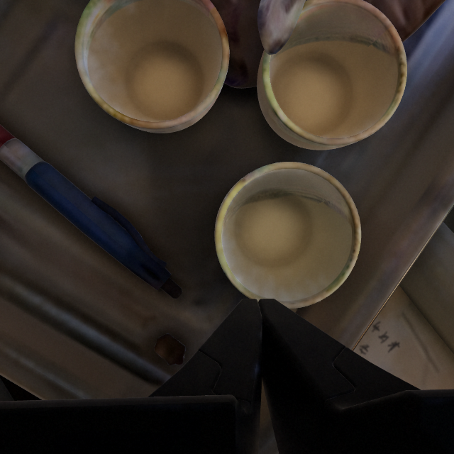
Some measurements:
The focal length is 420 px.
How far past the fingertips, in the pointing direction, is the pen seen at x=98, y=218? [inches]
Approximately 3.7 inches.
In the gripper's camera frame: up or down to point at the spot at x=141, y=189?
Up.
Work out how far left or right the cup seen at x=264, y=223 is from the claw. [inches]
0.5 inches to the right.
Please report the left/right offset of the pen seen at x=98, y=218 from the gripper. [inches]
2.6 inches to the left.
